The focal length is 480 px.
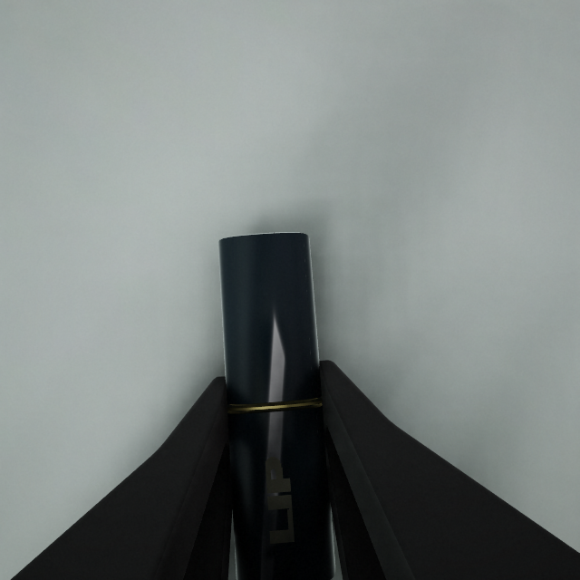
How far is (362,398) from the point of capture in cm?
8.5

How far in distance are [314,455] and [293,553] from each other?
1.9cm

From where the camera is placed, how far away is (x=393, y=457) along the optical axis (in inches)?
2.54

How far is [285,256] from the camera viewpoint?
0.103m

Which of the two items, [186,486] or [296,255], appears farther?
[296,255]

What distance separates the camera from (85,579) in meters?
0.049

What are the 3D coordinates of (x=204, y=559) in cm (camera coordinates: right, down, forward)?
(-1.6, 5.0, 8.9)

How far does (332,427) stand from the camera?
89 millimetres

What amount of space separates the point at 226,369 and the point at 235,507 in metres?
0.028

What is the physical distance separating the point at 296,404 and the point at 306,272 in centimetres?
2.8

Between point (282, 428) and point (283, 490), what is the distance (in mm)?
12

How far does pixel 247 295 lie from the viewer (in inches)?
4.01

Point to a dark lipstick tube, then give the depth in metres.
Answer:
(274, 504), 0.096 metres

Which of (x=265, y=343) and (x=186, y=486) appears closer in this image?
(x=186, y=486)

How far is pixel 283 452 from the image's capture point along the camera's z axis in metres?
0.098

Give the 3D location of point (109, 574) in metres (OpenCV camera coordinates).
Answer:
(-0.019, 0.029, 0.050)

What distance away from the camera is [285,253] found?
0.103 m
